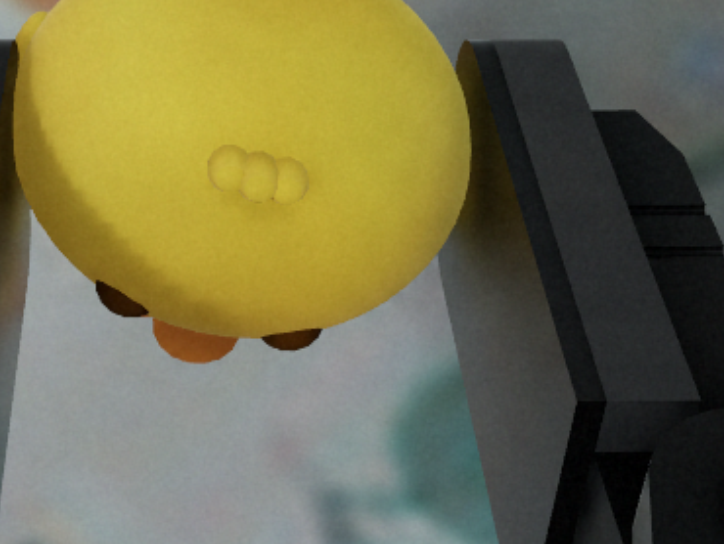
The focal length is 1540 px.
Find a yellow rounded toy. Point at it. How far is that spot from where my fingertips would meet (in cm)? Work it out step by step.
Where the fingertips would meet: at (239, 189), depth ≈ 11.3 cm
Yellow rounded toy: at (235, 151), depth ≈ 9.5 cm
Ahead = object depth - fingertip depth = 9.5 - 11.3 = -1.8 cm
Right of the fingertips ≈ -0.1 cm
Down from the fingertips ≈ -0.3 cm
Distance = √(ahead² + right² + down²) = √((-1.8)² + (-0.1)² + (-0.3)²) = 1.8 cm
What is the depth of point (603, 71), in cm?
19.4
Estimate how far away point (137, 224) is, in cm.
10.0
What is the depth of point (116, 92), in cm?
9.9
